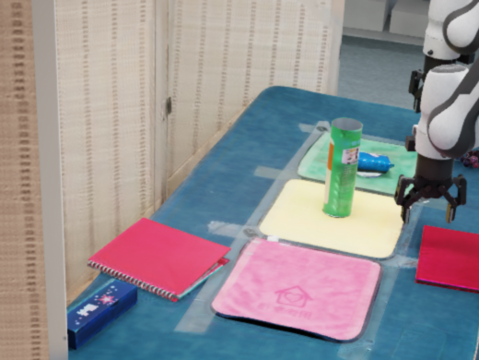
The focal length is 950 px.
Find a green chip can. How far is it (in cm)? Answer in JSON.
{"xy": [341, 128], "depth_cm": 204.1}
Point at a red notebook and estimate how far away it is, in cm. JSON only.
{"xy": [471, 258], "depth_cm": 195.3}
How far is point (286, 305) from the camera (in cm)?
177.2
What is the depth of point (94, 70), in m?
2.119
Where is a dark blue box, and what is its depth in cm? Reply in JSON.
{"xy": [104, 306], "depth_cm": 167.2}
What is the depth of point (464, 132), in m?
1.705
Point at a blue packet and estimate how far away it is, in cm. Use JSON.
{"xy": [370, 162], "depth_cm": 224.2}
